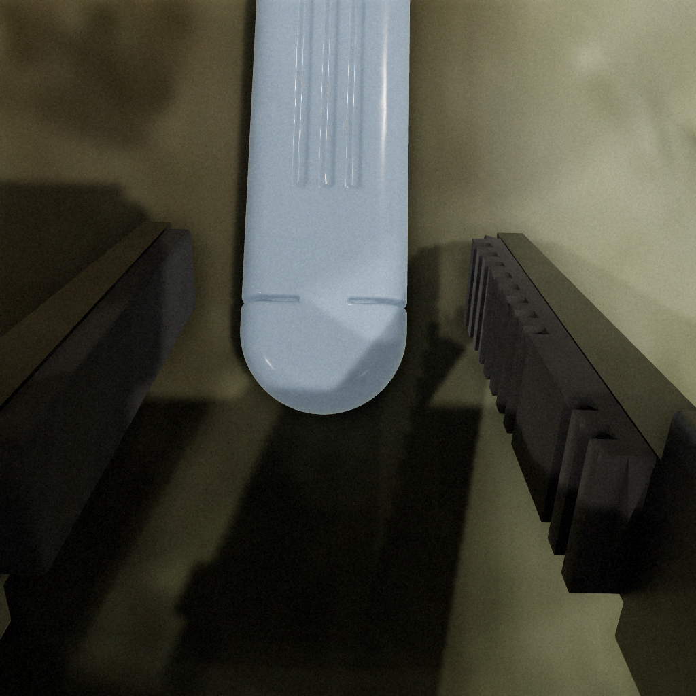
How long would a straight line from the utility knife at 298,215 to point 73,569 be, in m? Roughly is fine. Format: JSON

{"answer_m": 0.06}

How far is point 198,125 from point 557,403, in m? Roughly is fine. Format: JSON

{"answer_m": 0.08}

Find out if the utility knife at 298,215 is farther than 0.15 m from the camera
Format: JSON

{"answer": false}

